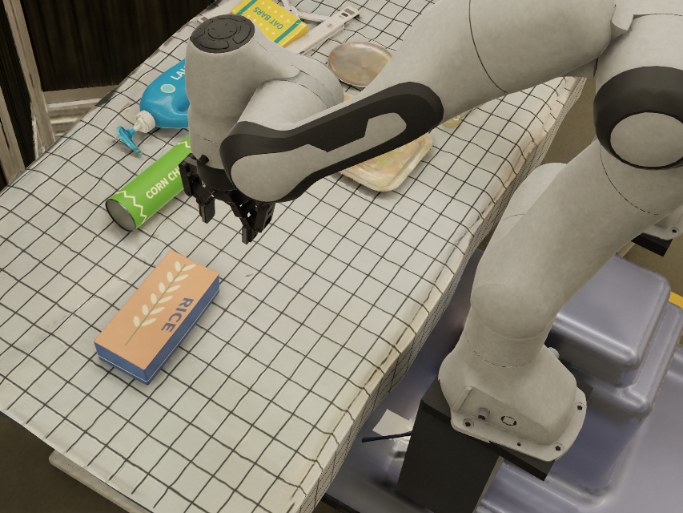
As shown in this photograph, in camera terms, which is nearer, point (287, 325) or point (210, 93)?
point (210, 93)

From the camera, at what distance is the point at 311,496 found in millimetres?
1324

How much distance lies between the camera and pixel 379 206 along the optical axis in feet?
5.24

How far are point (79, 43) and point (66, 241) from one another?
103.1 centimetres

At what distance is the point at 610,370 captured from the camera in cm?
143.5

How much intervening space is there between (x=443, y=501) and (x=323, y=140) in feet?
2.87

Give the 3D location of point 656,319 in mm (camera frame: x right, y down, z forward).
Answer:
(509, 102, 1463)

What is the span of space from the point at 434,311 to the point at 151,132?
617mm

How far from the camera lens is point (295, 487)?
126.7cm

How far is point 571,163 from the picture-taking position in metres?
0.99

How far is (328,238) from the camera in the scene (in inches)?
60.78

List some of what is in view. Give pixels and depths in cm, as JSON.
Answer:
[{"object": "green chips can", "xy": [127, 200], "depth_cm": 148.1}, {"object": "white folding stand", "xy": [313, 40], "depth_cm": 183.7}]

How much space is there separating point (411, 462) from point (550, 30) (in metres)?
0.92

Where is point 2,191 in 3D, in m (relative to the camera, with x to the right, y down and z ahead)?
(-0.586, -0.112, 1.570)

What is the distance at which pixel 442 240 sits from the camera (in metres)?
1.56

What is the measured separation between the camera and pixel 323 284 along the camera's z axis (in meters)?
1.48

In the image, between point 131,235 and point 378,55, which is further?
point 378,55
